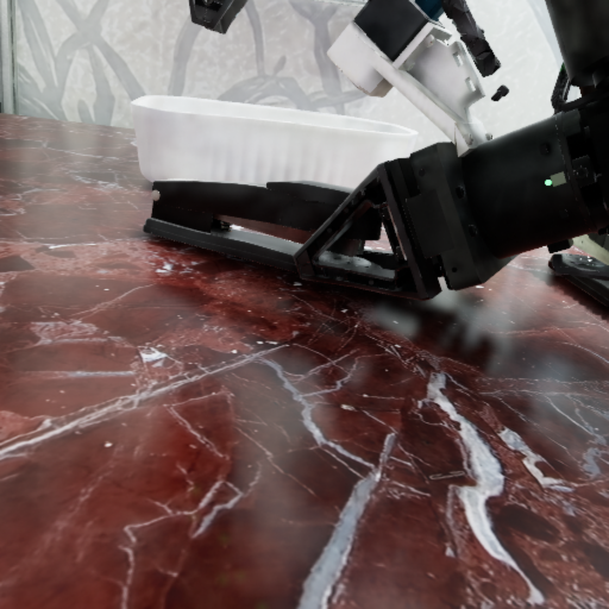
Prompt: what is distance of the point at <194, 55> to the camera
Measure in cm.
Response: Approximately 99.0 cm.

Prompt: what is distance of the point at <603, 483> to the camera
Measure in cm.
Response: Approximately 21.6 cm.

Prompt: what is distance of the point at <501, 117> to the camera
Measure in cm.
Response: Approximately 101.8 cm.

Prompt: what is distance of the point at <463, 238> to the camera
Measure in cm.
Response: Approximately 29.7 cm.

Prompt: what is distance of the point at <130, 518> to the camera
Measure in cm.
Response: Approximately 17.4 cm.

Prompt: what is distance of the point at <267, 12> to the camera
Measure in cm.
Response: Approximately 97.1 cm.

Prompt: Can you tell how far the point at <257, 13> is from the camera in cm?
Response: Approximately 97.2 cm.

